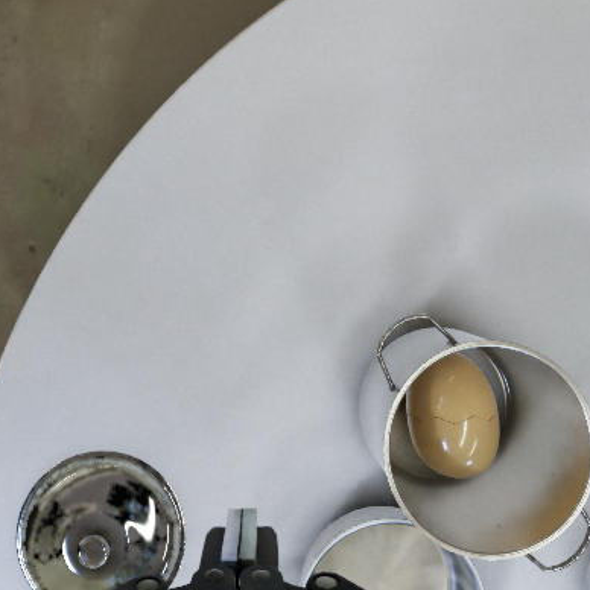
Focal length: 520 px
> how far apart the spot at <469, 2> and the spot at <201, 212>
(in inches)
7.9in.
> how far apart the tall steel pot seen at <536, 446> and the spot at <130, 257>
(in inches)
9.4in.
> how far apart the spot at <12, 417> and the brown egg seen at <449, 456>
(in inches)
9.2in.
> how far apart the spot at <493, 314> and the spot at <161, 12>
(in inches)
37.9in.
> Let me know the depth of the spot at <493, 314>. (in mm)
314mm.
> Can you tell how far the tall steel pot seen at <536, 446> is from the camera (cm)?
29.1cm.
